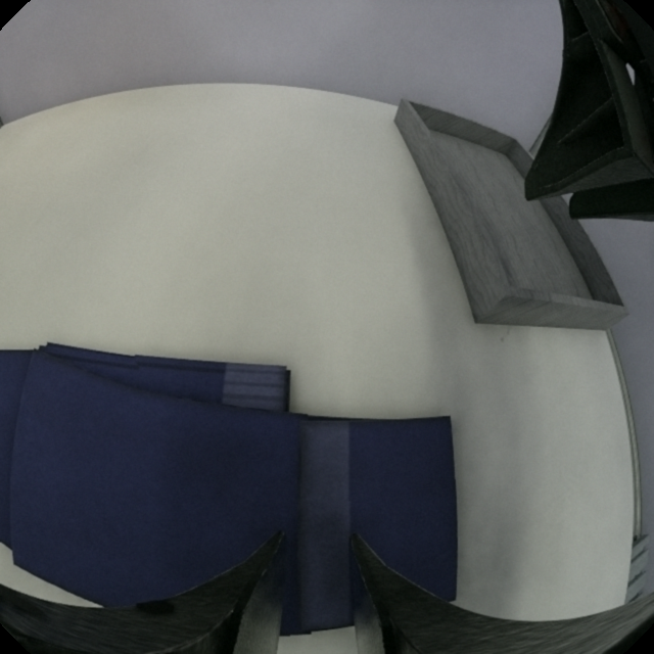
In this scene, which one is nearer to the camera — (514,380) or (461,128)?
(514,380)

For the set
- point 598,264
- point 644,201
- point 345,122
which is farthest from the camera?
point 345,122

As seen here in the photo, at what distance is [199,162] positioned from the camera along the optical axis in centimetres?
24.4

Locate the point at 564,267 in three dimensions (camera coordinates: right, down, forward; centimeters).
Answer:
(26.5, -6.7, 26.3)

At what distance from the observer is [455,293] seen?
0.215m

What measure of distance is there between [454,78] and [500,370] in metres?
0.462

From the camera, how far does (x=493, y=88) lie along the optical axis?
0.340m

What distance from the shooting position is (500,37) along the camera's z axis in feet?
0.837

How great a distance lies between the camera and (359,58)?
0.337 meters

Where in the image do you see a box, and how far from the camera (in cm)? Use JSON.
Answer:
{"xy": [502, 280], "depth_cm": 17.6}

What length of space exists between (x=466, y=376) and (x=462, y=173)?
0.255m

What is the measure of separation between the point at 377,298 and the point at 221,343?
4.09 inches

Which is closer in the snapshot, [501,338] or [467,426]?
[467,426]

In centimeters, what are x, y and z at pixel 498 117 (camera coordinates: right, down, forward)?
(30.0, -36.9, 38.5)

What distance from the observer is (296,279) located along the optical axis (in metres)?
0.197

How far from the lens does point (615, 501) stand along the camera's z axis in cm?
15.0

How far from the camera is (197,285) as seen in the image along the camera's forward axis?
183mm

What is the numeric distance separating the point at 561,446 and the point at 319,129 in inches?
15.52
